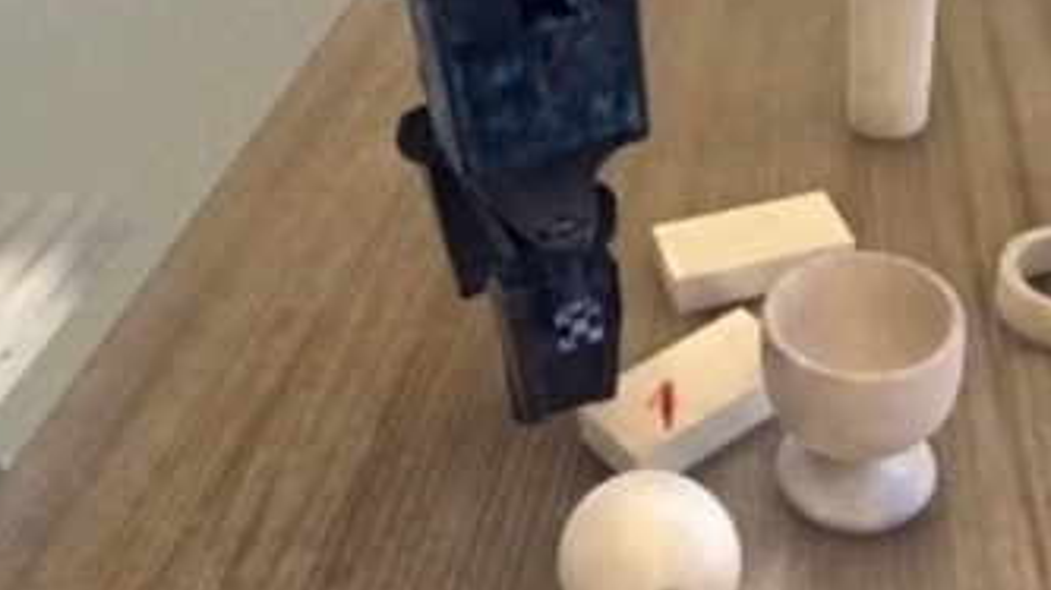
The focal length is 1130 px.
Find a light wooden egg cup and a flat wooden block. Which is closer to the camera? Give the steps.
Light wooden egg cup: at (863, 421), depth ≈ 25.7 cm
Flat wooden block: at (718, 250), depth ≈ 36.1 cm
Compare the depths: 25.7 < 36.1
Closer to the camera: light wooden egg cup
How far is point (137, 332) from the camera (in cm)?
37.8
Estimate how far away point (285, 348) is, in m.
0.365
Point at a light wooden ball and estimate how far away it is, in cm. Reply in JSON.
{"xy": [661, 537], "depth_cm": 24.4}
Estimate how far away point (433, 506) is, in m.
0.309
